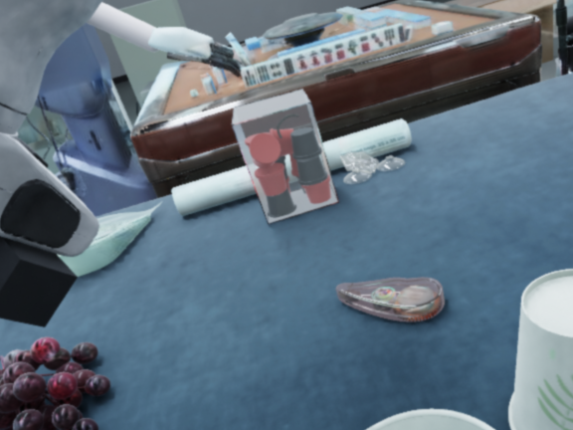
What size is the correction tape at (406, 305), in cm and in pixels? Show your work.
Real size ≈ 8.5 cm
Opposite edges: (339, 299), (444, 299)
Apparent size = 444 - 339 = 105 px
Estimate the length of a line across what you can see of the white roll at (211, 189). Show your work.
Real size ≈ 3.7 cm
Opposite edges: (208, 177), (217, 205)
Apparent size = √((217 - 208)² + (205 - 177)²) = 29 px
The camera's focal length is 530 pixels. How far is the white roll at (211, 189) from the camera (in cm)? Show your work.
Distance = focal length × real size / apparent size = 530 × 3.7 / 29 = 67.6 cm
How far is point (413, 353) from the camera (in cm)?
36.3
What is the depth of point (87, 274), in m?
0.589
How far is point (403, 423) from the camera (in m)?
0.217
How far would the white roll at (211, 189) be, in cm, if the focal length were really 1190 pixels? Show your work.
Distance = focal length × real size / apparent size = 1190 × 3.7 / 29 = 151.8 cm
